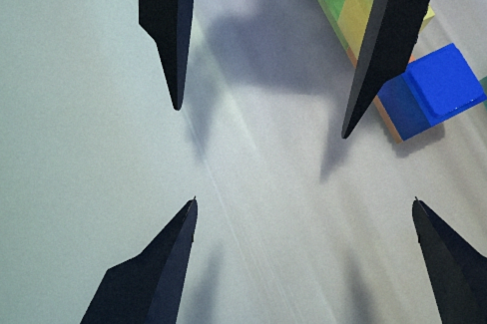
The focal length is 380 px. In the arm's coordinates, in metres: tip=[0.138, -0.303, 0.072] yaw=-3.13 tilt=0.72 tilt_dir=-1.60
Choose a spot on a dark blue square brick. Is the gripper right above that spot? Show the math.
Dark blue square brick: at (444, 92)
Where the gripper would land: (288, 201)
Error right in the picture ≈ 0.069 m
Error up in the picture ≈ 0.047 m
Picture right, in the arm's axes = (cos(yaw), sin(yaw)) = (cos(-3.13), sin(-3.13)) = (-1.000, -0.012)
Picture up, in the arm's axes = (-sin(yaw), cos(yaw)) = (0.012, -1.000)
Move = error right × picture right + error up × picture up = 0.069 × (-1.000, -0.012) + 0.047 × (0.012, -1.000) = (-0.068, -0.048) m
Target = tip + move = (0.138, -0.303) + (-0.068, -0.048) = (0.070, -0.351) m
Length of the move = √((-0.068)² + (-0.048)²) = 0.083 m
Lined up (within 0.02 m)? 0.083 ≥ 0.02, so no
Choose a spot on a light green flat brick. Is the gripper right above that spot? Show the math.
Light green flat brick: at (332, 8)
Where the gripper would land: (288, 201)
Error right in the picture ≈ 0.026 m
Error up in the picture ≈ 0.113 m
Picture right, in the arm's axes = (cos(yaw), sin(yaw)) = (cos(-3.13), sin(-3.13)) = (-1.000, -0.012)
Picture up, in the arm's axes = (-sin(yaw), cos(yaw)) = (0.012, -1.000)
Move = error right × picture right + error up × picture up = 0.026 × (-1.000, -0.012) + 0.113 × (0.012, -1.000) = (-0.025, -0.113) m
Target = tip + move = (0.138, -0.303) + (-0.025, -0.113) = (0.113, -0.416) m
Length of the move = √((-0.025)² + (-0.113)²) = 0.116 m
Lined up (within 0.02 m)? 0.116 ≥ 0.02, so no
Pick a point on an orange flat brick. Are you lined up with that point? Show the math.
Orange flat brick: at (393, 134)
Where the gripper would land: (288, 201)
Error right in the picture ≈ 0.060 m
Error up in the picture ≈ 0.037 m
Picture right, in the arm's axes = (cos(yaw), sin(yaw)) = (cos(-3.13), sin(-3.13)) = (-1.000, -0.012)
Picture up, in the arm's axes = (-sin(yaw), cos(yaw)) = (0.012, -1.000)
Move = error right × picture right + error up × picture up = 0.060 × (-1.000, -0.012) + 0.037 × (0.012, -1.000) = (-0.060, -0.038) m
Target = tip + move = (0.138, -0.303) + (-0.060, -0.038) = (0.078, -0.341) m
Length of the move = √((-0.060)² + (-0.038)²) = 0.071 m
Lined up (within 0.02 m)? 0.071 ≥ 0.02, so no
